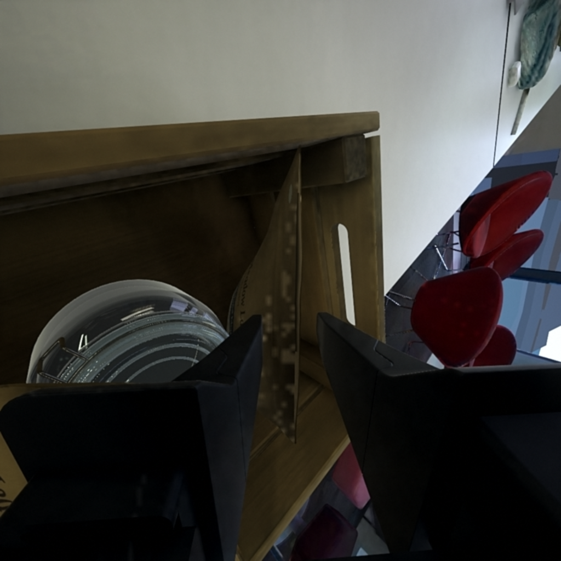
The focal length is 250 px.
Query: In three-dimensional space, how far apart are the tub chair near (470, 313) and the paper bag near (279, 279)?
A: 174.9 centimeters
B: 319.8 centimeters
C: 95.7 centimeters
D: 52.3 centimeters
Result: A: 174.9 centimeters
Query: Of the spot at pixel (547, 12) and the spot at pixel (248, 293), which lies nearer to the camera?
A: the spot at pixel (248, 293)
B: the spot at pixel (547, 12)
Result: A: the spot at pixel (248, 293)
Query: I'd like to know how much farther the tub chair near (470, 313) is than the paper bag near (279, 279) from where the camera is.
A: 73.4 centimeters
B: 40.3 centimeters
C: 133.7 centimeters
D: 22.1 centimeters
Result: C: 133.7 centimeters
Query: Need depth of the spot at pixel (560, 0) from the camera.
A: 71.2 centimeters
B: 115.1 centimeters
C: 186.0 centimeters
Result: A: 71.2 centimeters
